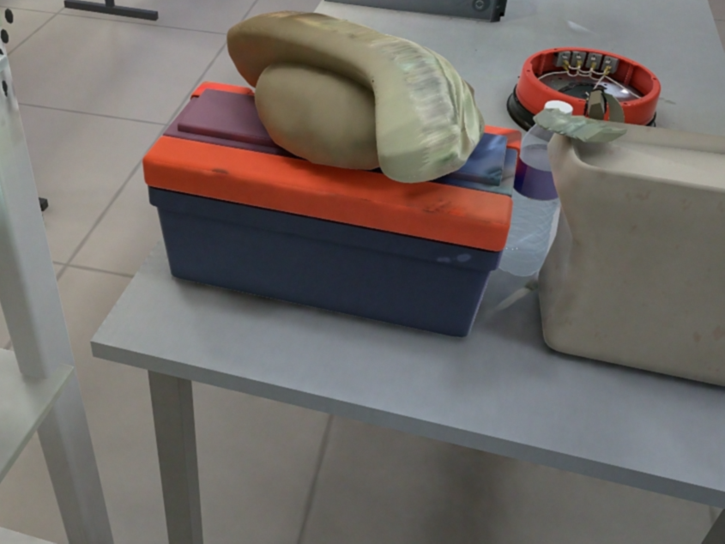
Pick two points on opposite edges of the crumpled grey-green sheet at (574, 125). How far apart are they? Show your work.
Physical span: about 7.9 cm
Edge pixels: (537, 114), (615, 138)
Span in pixels = sqrt((615 - 537)^2 + (138 - 114)^2) = 82 px
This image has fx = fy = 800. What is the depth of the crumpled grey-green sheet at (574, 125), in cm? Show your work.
Depth = focal length * physical span / span in pixels = 800 * 7.9 / 82 = 77.1 cm
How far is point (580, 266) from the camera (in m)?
0.82
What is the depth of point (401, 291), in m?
0.89
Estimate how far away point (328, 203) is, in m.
0.83
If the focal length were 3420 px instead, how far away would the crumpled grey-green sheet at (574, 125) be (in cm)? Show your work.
Depth = focal length * physical span / span in pixels = 3420 * 7.9 / 82 = 329.5 cm
